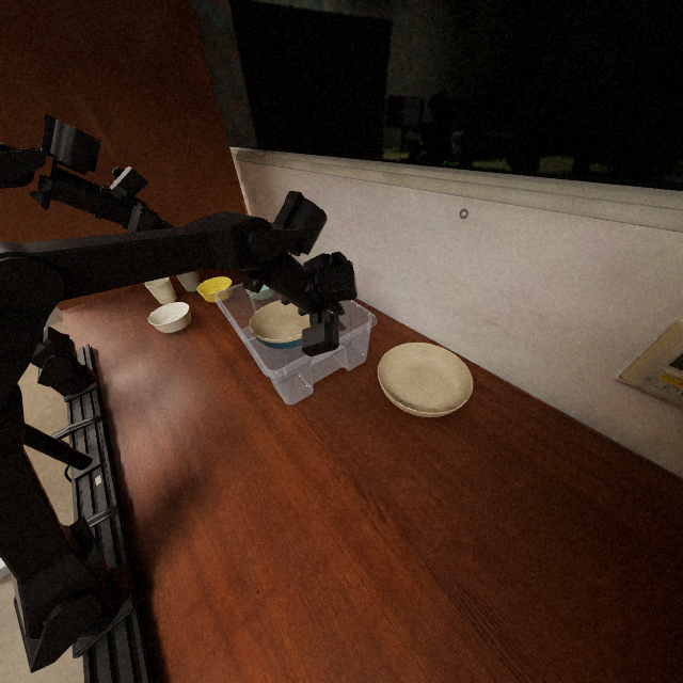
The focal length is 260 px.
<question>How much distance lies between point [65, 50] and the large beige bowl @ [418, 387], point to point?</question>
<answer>In the real scene, point [65, 50] and the large beige bowl @ [418, 387] are separated by 1281 millimetres, point to point.</answer>
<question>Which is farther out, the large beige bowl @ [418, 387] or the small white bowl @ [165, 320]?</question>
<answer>Of the large beige bowl @ [418, 387] and the small white bowl @ [165, 320], the one farther from the camera is the small white bowl.</answer>
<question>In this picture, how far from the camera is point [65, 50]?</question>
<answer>The camera is separated from point [65, 50] by 688 millimetres.</answer>
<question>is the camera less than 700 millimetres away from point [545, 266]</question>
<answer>Yes</answer>
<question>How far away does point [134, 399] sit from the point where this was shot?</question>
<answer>The range from the camera to point [134, 399] is 624 millimetres.</answer>
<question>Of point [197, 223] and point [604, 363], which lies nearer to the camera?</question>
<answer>Of point [197, 223] and point [604, 363], the one in front from the camera's view is point [197, 223].</answer>
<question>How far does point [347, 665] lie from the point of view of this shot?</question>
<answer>Point [347, 665] is at a depth of 309 millimetres.</answer>
